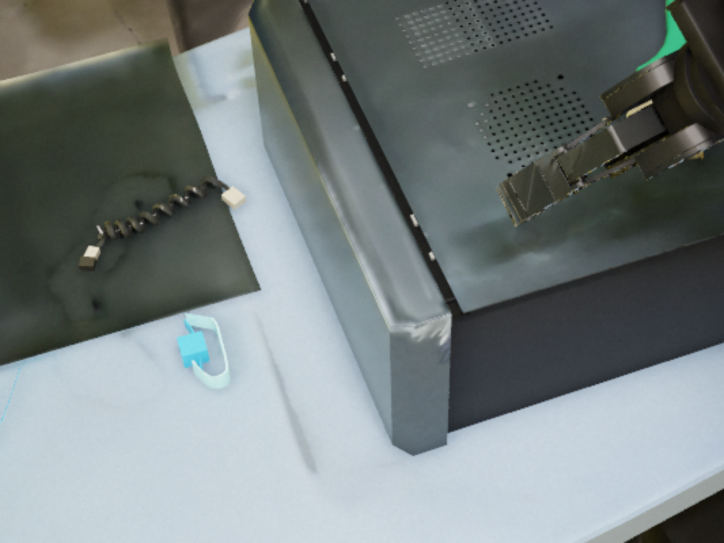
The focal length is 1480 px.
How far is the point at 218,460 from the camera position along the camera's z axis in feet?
3.60

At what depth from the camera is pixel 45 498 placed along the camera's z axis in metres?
1.08

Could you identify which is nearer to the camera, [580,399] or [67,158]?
[580,399]

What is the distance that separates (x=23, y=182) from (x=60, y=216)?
0.173 ft

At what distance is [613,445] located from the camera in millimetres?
1096

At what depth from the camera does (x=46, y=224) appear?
1236mm

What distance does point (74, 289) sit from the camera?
1.19 meters

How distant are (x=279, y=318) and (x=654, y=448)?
0.31m

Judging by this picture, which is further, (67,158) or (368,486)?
(67,158)

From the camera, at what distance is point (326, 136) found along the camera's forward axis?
3.487 feet

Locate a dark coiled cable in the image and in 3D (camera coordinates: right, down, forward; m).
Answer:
[231, 193], at (-0.109, -0.065, 1.242)

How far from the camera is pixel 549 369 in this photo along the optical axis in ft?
3.56

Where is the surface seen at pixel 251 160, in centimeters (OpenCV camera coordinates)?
(-9.5, -9.5, 127.6)

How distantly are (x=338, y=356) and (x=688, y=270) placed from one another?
277 mm

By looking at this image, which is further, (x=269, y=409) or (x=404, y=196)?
(x=269, y=409)

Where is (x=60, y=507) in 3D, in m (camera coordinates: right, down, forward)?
(-0.219, 0.171, 1.078)

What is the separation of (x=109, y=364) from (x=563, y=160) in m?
0.48

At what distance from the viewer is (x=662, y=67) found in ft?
2.53
